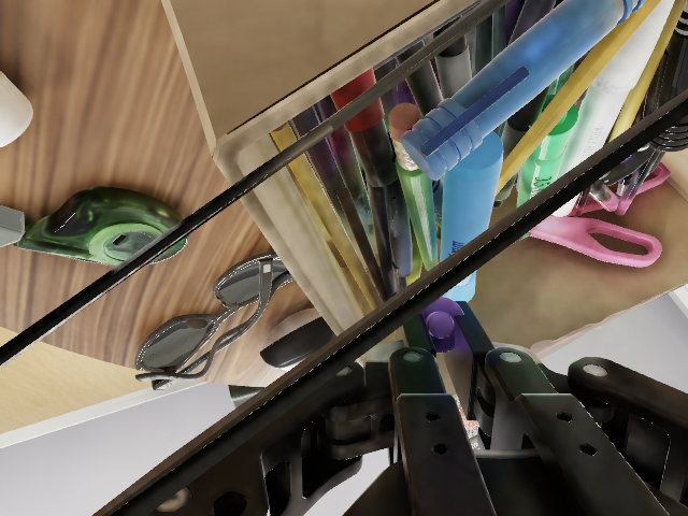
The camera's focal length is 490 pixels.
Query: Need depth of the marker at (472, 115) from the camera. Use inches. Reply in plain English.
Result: The distance between the lens and the marker at (472, 115) is 4.2 in.
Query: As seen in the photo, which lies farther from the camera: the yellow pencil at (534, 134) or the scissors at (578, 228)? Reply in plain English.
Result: Between the yellow pencil at (534, 134) and the scissors at (578, 228), the object deeper in the scene is the scissors.
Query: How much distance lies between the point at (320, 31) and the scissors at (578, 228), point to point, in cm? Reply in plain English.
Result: The Euclidean distance from the point at (320, 31) to the scissors at (578, 228) measures 23.7 cm.
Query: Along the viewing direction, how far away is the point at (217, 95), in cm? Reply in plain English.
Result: From where the picture was taken, the point at (217, 95) is about 7.7 cm away.
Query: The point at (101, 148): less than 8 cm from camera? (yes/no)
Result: No
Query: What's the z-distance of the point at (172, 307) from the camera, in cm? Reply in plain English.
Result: The point at (172, 307) lies at roughly 28.8 cm from the camera.
